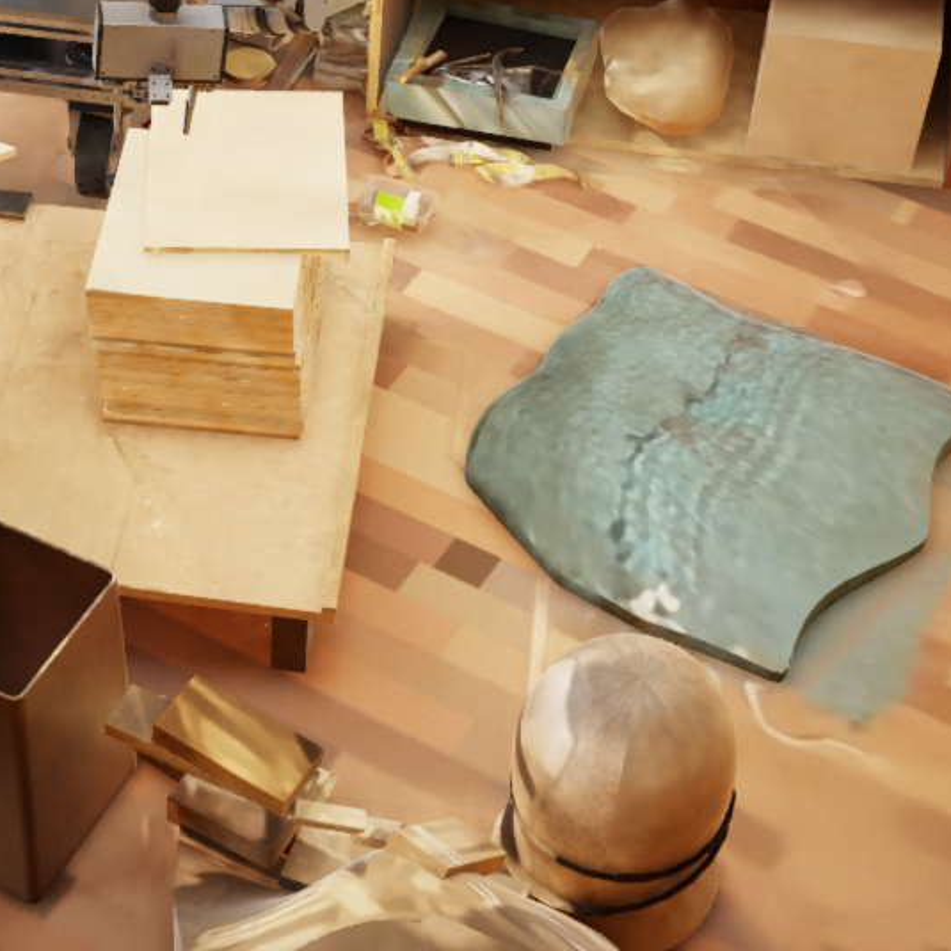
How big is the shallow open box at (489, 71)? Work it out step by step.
Real size ≈ 28.9 cm
Endpoints: (396, 56), (584, 88)
Size in the image = √((584 − 396)² + (88 − 56)²) = 191 px
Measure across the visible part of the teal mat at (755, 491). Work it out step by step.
Real size ≈ 56.8 cm
Endpoints: (503, 392), (915, 555)
Size in the image = √((915 − 503)² + (555 − 392)²) = 443 px
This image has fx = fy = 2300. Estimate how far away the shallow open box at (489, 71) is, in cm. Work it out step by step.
Distance = focal length × real size / size in the image = 2300 × 28.9 / 191 = 348.0 cm
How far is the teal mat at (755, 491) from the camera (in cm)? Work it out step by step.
Distance = focal length × real size / size in the image = 2300 × 56.8 / 443 = 294.9 cm
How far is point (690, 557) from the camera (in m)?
2.85
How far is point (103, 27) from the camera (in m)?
2.66
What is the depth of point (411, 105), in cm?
346.7
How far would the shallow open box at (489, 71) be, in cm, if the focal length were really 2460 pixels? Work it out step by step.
Distance = focal length × real size / size in the image = 2460 × 28.9 / 191 = 372.2 cm
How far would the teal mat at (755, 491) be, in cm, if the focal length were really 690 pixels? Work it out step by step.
Distance = focal length × real size / size in the image = 690 × 56.8 / 443 = 88.5 cm
